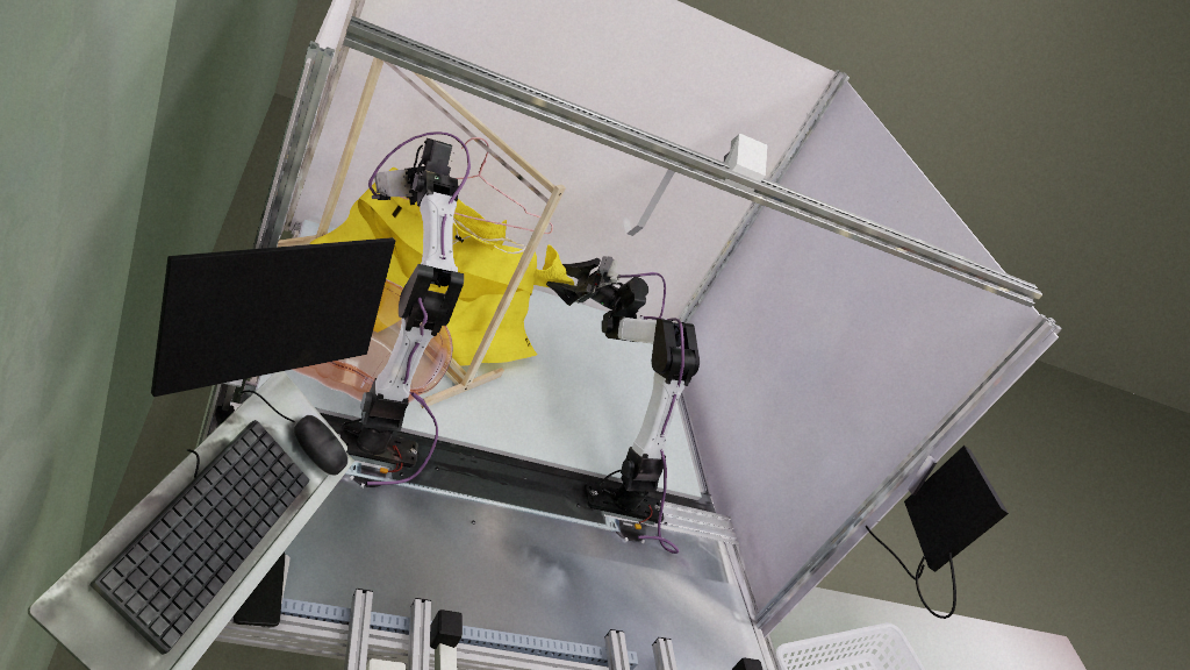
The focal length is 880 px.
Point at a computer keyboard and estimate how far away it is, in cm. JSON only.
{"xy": [231, 519], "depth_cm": 119.1}
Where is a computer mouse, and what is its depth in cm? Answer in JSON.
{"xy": [321, 446], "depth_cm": 135.0}
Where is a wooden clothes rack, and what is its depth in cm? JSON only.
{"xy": [459, 373], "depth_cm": 214.4}
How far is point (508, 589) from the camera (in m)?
1.776
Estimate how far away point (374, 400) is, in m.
1.796
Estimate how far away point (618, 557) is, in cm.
197.1
